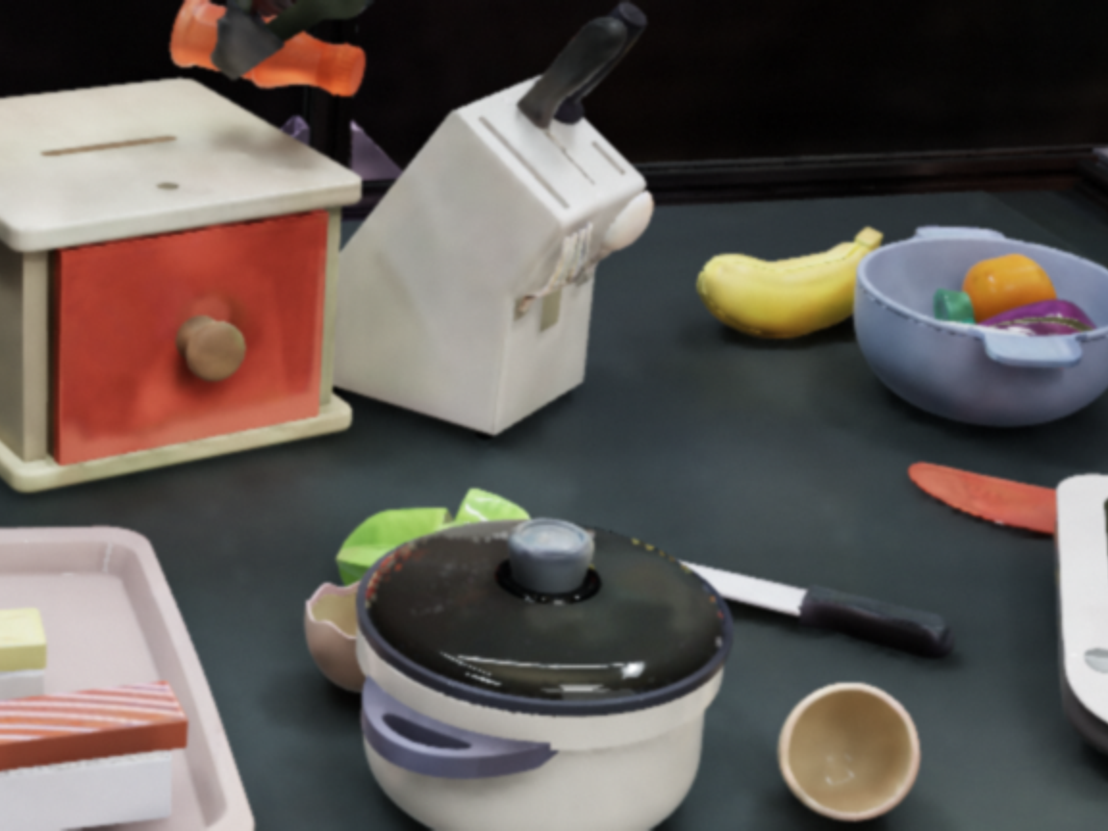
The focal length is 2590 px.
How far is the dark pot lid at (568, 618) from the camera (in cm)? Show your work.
True size ≈ 11.6 cm
Opposite edges: (355, 618), (732, 618)
Apparent size = 732 - 355 = 377 px
Depth = focal length * true size / apparent size = 2590 * 11.6 / 377 = 79.7 cm
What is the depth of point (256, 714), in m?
0.85
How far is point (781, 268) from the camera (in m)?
1.18
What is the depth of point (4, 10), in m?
1.23
